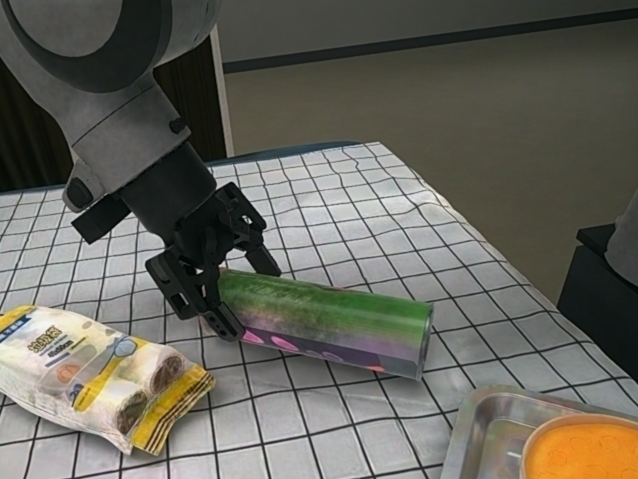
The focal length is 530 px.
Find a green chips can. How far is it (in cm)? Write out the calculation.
Position in the image: (315, 324)
Endpoints: (316, 357), (327, 285)
Size in pixels = sqrt((327 - 316)**2 + (357 - 285)**2) = 73 px
Physical size ~ 6.4 cm
Depth = focal length * physical size / size in pixels = 530 * 6.4 / 73 = 46.5 cm
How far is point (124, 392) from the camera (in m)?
0.422
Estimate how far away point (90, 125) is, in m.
0.399
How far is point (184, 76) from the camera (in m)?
1.107
